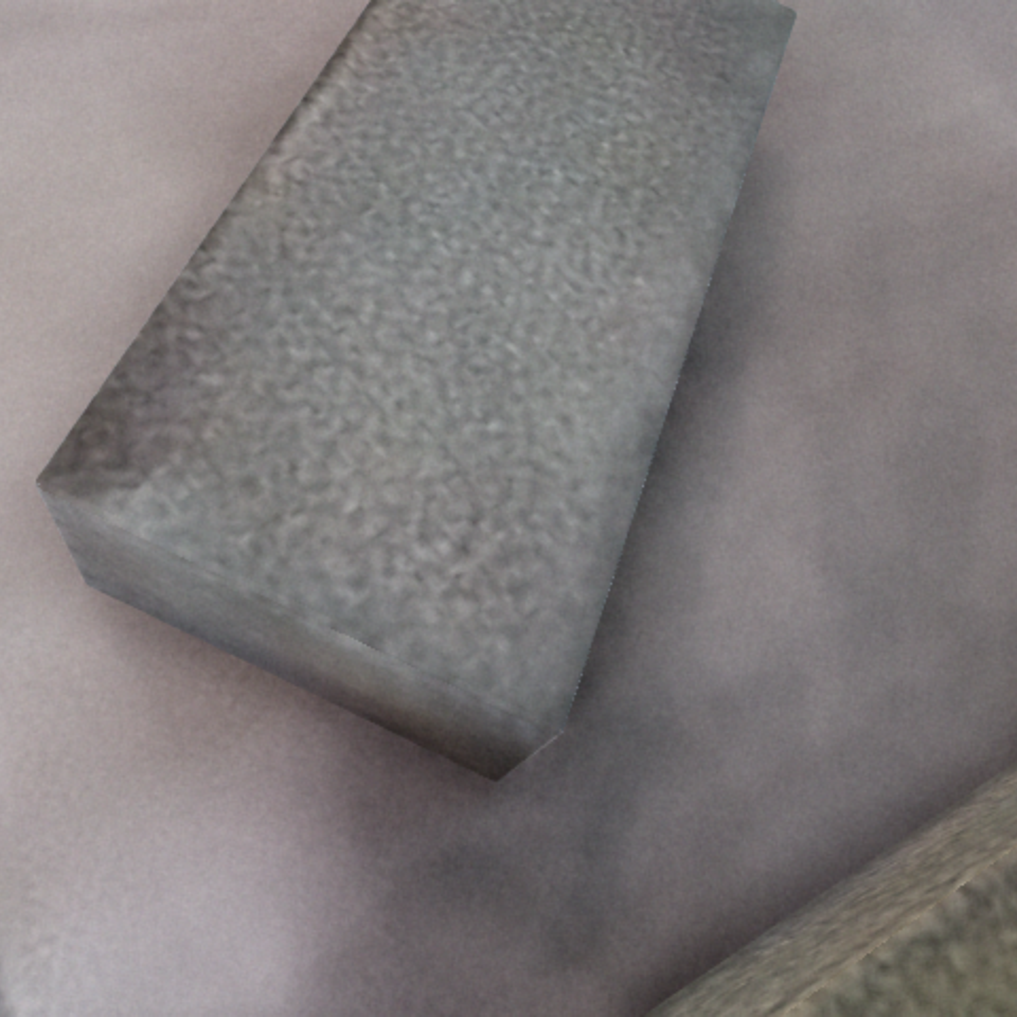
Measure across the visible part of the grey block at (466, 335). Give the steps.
Physical size ≈ 5.4 cm
Opposite edges: (197, 248), (670, 402)
Size in pixels = √((670 − 197)² + (402 − 248)²) = 497 px
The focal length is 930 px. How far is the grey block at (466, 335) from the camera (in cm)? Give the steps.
Depth = focal length × physical size / size in pixels = 930 × 5.4 / 497 = 10.1 cm
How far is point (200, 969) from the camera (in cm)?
9.5
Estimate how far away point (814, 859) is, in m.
0.11
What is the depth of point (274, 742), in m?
0.10
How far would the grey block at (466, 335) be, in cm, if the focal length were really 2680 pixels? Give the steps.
Depth = focal length × physical size / size in pixels = 2680 × 5.4 / 497 = 29.1 cm
